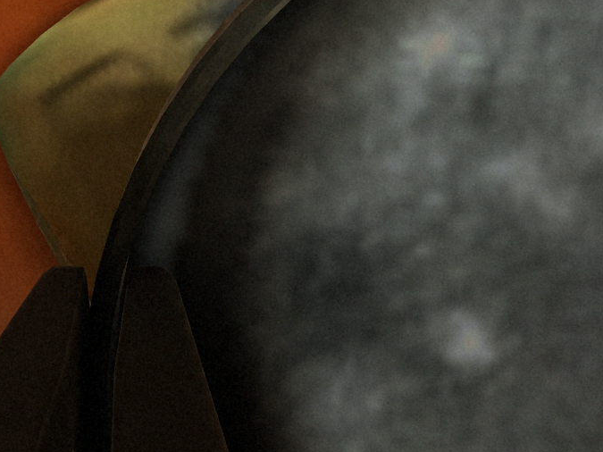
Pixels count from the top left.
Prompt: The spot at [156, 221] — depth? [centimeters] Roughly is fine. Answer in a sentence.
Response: The estimated depth of the spot at [156, 221] from the camera is 11cm.

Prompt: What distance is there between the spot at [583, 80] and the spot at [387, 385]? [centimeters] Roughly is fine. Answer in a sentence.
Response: The Euclidean distance from the spot at [583, 80] to the spot at [387, 385] measures 3cm.

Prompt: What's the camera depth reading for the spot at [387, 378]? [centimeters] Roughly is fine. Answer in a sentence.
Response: The spot at [387, 378] appears at a camera distance of 12cm.

